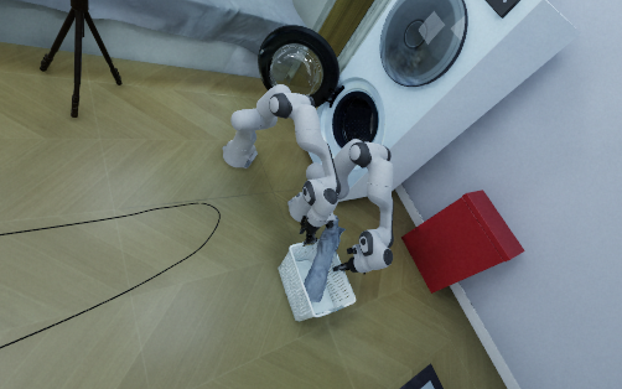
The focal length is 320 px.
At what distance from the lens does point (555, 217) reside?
1.647m

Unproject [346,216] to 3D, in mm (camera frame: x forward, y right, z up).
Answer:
(2095, 250, -139)

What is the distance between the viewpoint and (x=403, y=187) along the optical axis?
2.443m

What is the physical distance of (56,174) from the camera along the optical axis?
56.19 inches

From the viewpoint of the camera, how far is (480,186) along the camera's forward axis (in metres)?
1.966

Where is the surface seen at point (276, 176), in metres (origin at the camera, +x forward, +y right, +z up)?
(1.996, -0.196, 0.116)

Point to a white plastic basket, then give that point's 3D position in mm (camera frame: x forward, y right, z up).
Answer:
(306,315), at (1451, -8, -540)

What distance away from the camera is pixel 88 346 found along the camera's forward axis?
1178 mm

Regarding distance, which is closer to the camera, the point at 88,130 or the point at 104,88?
the point at 88,130

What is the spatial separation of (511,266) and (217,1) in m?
2.358

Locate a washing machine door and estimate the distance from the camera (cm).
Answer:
(416,19), 138.1 cm

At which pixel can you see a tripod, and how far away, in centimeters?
(76,0), 131.1 centimeters

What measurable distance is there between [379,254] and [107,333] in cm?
106.1

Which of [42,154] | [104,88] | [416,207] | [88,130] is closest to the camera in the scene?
[42,154]

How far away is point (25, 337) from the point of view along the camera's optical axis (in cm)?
111.7

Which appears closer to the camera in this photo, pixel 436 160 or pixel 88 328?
pixel 88 328

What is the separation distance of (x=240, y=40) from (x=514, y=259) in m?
2.207

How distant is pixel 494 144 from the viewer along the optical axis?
1.864 metres

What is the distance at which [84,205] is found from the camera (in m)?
1.413

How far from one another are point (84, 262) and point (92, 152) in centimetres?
52.9

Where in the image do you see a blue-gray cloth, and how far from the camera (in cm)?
(325, 260), 151.3 cm
